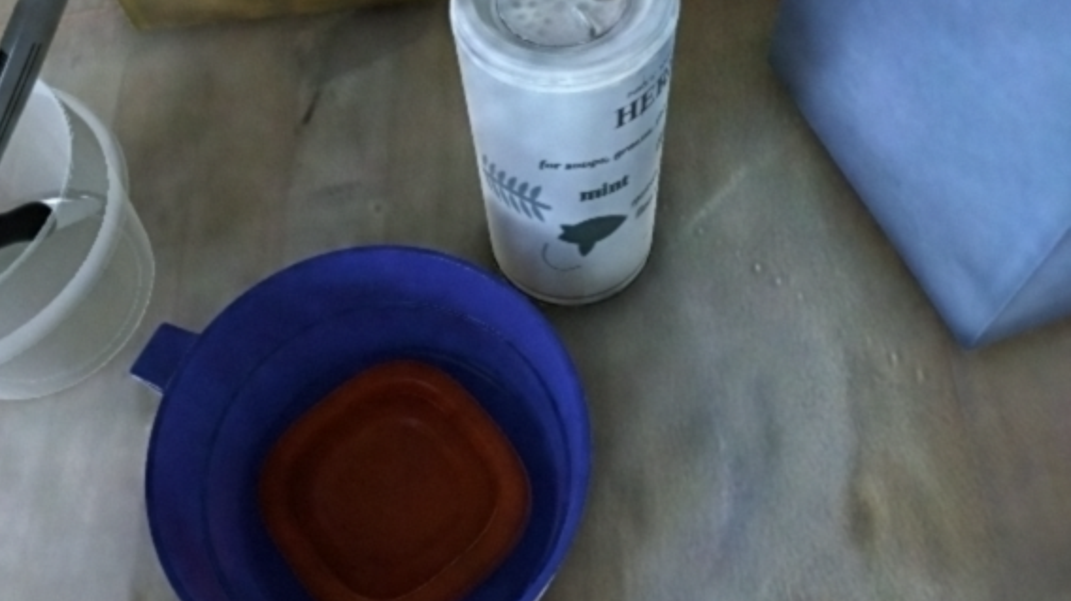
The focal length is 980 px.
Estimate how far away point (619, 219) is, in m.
0.254
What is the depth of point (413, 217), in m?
0.315
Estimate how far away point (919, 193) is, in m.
0.266
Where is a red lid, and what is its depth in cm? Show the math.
Location: (395, 443)
Edge pixels: (296, 576), (492, 420)
Span in the image = sqrt((492 - 296)^2 + (576 - 420)^2) = 251 px
Real span ≈ 6.5 cm
Depth = focal length * real span / span in the image = 980 * 6.5 / 251 = 25.4 cm
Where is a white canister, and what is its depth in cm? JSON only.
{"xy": [530, 48], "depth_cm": 20.7}
